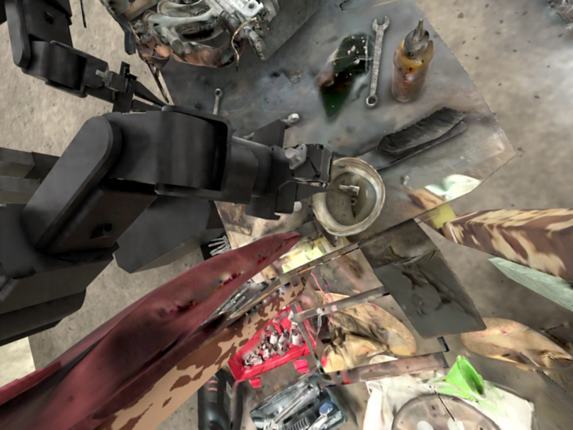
(1) what depth is point (184,118) at
Answer in a sentence.
Solution: The camera sees point (184,118) at a depth of 0.184 m.
(2) Find out if the dark grey plate at (444,298) is farther than 0.17 m from the camera
(yes/no)
Solution: yes
(3) How far from the camera would you say the grey carburetor at (130,47) is? Answer in a sentence.
Solution: From the viewpoint of this photo, the grey carburetor at (130,47) is 0.408 m away.
(4) Not the pixel distance, the real one: how far is the brown oil bottle at (405,77) from the crumpled beige material at (344,334)? Reply in plain English.
Solution: Straight-line distance, the brown oil bottle at (405,77) to the crumpled beige material at (344,334): 0.849 m.
